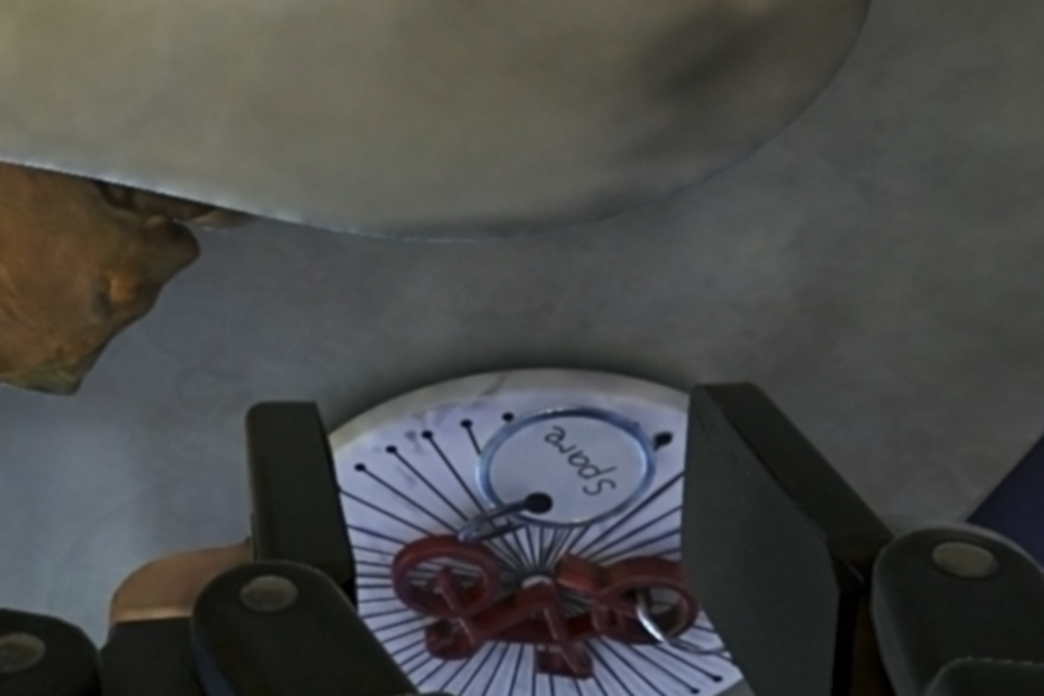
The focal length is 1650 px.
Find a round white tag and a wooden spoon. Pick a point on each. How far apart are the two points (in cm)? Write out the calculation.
Round white tag: at (568, 443), depth: about 28.5 cm
Wooden spoon: at (478, 87), depth: about 18.9 cm
Difference across the image: about 6.1 cm
Depth difference = 28.5 - 18.9 = 9.6 cm
Total distance = sqrt(difference across the image^2 + depth difference^2) = sqrt(6.1^2 + 9.6^2) = 11.4 cm
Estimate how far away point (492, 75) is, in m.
0.189
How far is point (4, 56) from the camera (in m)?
0.182
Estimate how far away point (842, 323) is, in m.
0.278
